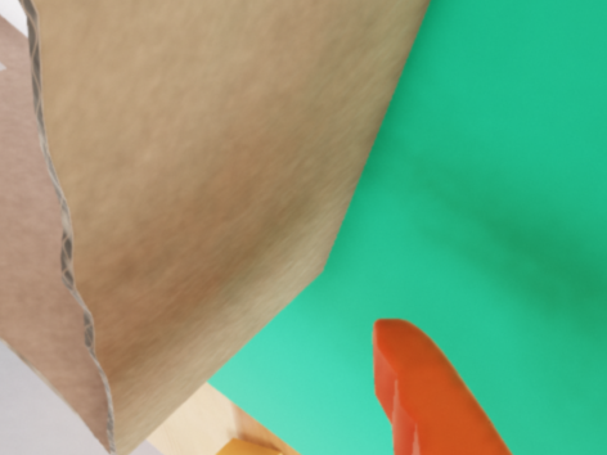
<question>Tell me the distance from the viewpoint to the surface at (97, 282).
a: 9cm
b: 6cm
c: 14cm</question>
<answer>a</answer>
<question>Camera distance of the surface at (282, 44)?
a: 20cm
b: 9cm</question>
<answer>b</answer>
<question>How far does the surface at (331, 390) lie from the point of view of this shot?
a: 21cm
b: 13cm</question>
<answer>a</answer>
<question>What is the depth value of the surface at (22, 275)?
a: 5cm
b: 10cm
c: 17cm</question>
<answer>c</answer>
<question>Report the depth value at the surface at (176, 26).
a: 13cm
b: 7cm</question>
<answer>b</answer>
